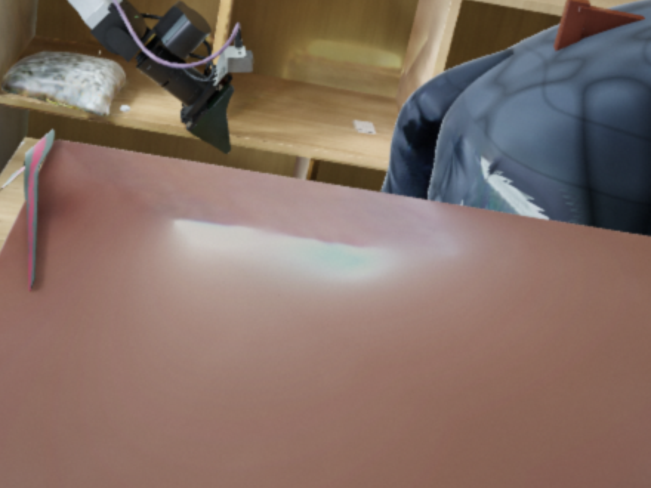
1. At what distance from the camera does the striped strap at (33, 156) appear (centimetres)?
108
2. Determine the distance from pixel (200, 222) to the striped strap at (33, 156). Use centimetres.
19
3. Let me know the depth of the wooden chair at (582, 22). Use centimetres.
150
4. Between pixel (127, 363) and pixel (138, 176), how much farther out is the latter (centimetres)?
27
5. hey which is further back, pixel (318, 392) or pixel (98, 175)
pixel (98, 175)
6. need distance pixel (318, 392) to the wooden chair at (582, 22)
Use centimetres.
86
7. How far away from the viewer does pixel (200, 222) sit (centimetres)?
104
